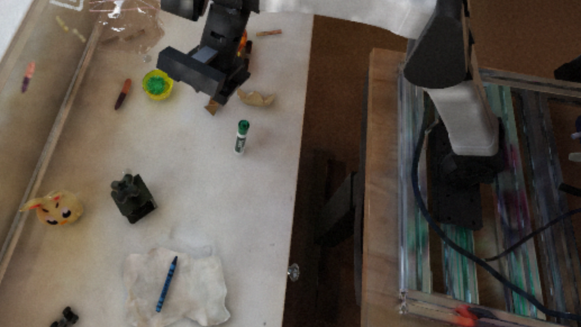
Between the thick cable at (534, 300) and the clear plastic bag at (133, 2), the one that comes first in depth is the clear plastic bag.
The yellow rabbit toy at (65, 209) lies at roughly 54.6 cm from the camera.
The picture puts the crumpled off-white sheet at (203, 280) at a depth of 60.6 cm.
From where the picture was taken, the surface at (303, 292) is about 151.5 cm away.
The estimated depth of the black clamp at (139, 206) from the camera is 58.6 cm.
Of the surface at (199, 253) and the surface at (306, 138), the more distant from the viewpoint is the surface at (306, 138).
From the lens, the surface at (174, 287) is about 60.0 cm away.
